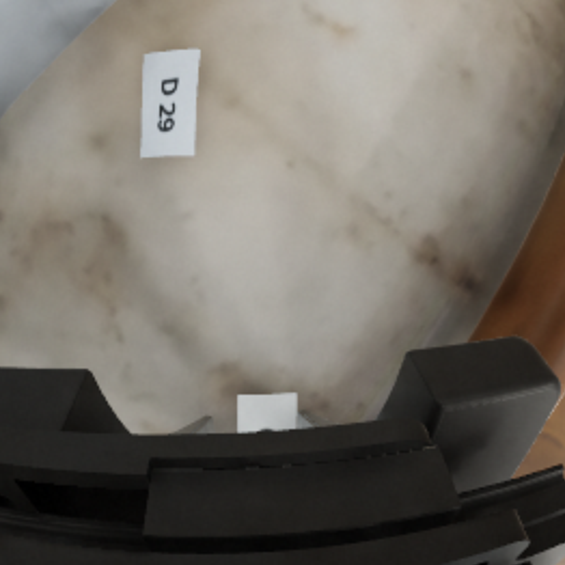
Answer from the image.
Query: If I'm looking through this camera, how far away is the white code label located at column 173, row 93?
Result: Approximately 5.1 inches
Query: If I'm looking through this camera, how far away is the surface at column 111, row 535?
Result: Approximately 1.5 inches
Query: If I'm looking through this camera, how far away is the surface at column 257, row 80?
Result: Approximately 5.3 inches
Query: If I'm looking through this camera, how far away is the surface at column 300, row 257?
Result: Approximately 5.9 inches
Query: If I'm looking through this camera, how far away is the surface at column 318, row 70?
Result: Approximately 5.3 inches
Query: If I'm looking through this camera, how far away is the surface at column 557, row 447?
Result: Approximately 5.4 inches
